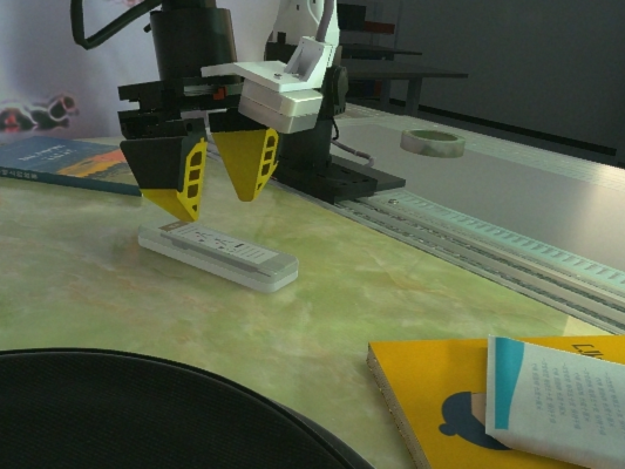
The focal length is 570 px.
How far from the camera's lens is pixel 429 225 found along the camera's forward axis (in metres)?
0.595

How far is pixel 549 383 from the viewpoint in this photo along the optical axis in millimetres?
300

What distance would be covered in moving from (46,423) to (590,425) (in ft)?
0.775

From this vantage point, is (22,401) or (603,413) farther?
(603,413)

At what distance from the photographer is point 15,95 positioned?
771 millimetres

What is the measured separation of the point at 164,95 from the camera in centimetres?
38.6

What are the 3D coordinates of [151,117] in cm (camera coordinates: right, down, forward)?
(-11.0, -8.0, 39.6)

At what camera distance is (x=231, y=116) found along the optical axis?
46.1 centimetres

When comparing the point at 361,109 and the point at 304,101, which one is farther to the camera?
the point at 361,109

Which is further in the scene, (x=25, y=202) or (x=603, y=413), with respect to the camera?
(x=25, y=202)

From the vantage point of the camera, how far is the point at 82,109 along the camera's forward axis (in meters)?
0.834

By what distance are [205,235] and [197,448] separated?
0.307 m

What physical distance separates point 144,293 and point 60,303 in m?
0.053

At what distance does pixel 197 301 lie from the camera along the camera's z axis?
15.62 inches

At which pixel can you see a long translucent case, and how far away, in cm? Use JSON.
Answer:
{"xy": [259, 271], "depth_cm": 41.1}

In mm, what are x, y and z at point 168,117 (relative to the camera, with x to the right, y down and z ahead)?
(-96, -78, 386)

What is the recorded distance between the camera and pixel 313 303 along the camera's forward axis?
16.13 inches

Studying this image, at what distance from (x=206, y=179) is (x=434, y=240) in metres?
0.275
